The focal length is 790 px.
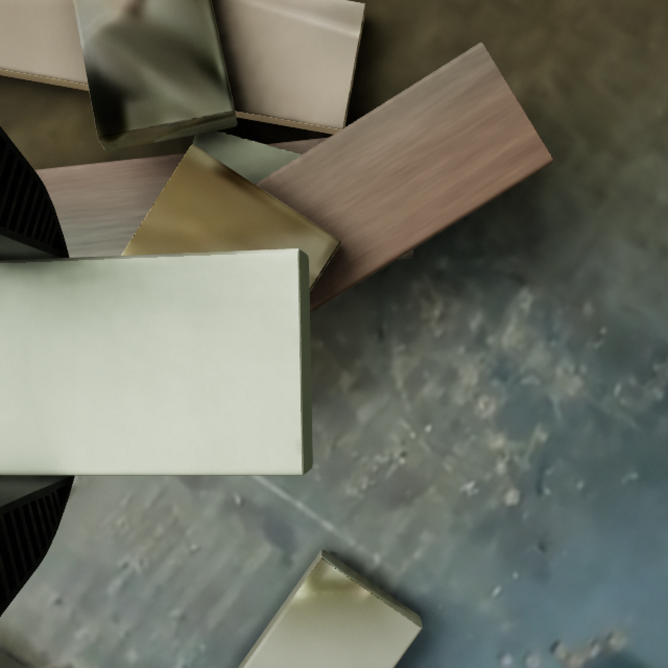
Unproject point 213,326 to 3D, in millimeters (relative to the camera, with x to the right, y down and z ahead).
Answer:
(-25, -2, 167)

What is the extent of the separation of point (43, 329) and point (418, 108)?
15.3 centimetres

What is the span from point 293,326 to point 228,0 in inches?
7.06

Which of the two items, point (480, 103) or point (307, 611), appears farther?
point (307, 611)

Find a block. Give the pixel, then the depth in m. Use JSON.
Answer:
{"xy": [90, 328], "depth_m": 0.171}

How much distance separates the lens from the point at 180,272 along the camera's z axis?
0.168m

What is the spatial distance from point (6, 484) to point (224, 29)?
7.67 inches

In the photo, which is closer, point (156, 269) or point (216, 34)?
point (156, 269)

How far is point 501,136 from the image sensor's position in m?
0.268

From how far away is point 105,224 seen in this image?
29.7cm

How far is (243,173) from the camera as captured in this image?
282 millimetres

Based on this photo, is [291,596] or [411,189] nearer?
[411,189]

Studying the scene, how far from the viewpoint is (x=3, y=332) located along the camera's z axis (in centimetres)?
17.3

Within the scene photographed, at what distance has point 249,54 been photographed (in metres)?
0.293

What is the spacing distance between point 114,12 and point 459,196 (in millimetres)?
136

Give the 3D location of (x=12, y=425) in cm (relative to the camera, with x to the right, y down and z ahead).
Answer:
(-7.0, 2.0, 17.2)

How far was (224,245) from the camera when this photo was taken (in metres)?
0.259

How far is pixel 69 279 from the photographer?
0.563 feet
